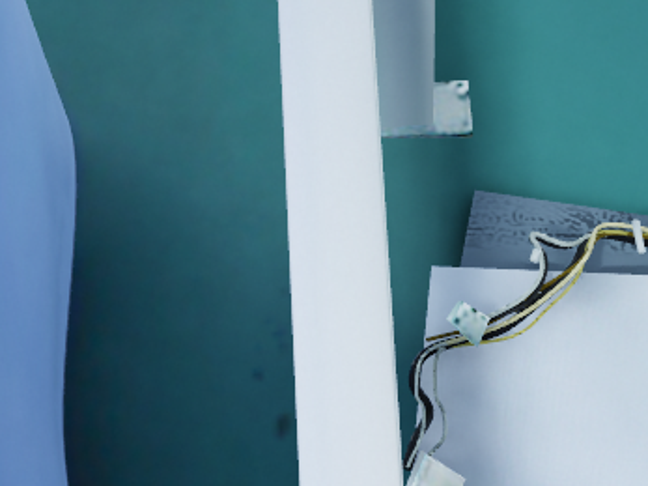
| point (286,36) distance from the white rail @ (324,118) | 0.034m |
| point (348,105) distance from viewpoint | 0.790m |
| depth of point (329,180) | 0.778m |
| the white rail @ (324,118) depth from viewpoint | 0.788m |
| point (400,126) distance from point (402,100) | 0.029m |
